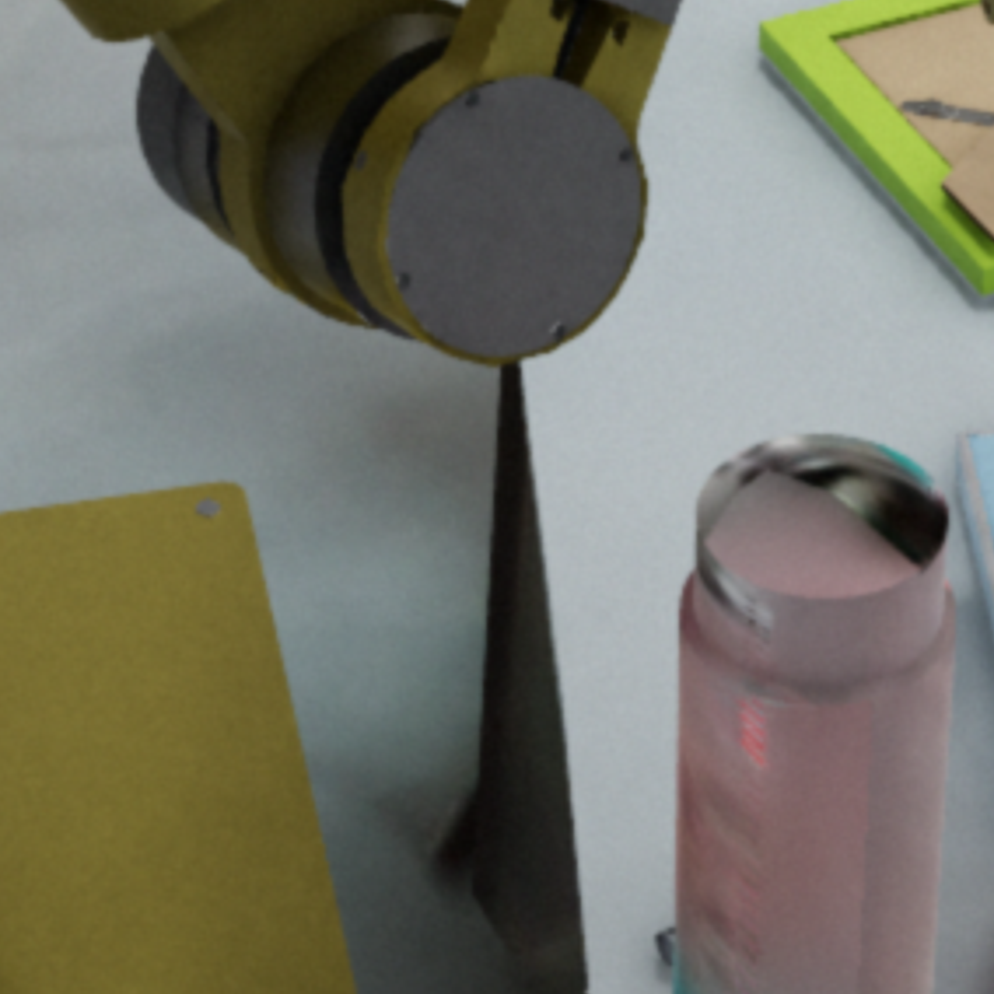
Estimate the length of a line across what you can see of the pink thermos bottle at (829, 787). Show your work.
True span ~ 6.6 cm
Opposite edges: (676, 783), (944, 790)
Apparent span = sqrt((944 - 676)**2 + (790 - 783)**2) = 268 px
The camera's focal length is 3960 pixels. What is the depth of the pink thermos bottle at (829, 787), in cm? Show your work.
Distance from the camera = focal length * true span / apparent span = 3960 * 6.6 / 268 = 97.5 cm
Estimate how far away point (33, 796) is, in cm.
173.7
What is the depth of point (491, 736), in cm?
200.8
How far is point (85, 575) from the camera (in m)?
1.860
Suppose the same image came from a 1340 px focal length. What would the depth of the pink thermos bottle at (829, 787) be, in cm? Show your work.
Distance from the camera = focal length * true span / apparent span = 1340 * 6.6 / 268 = 33.0 cm
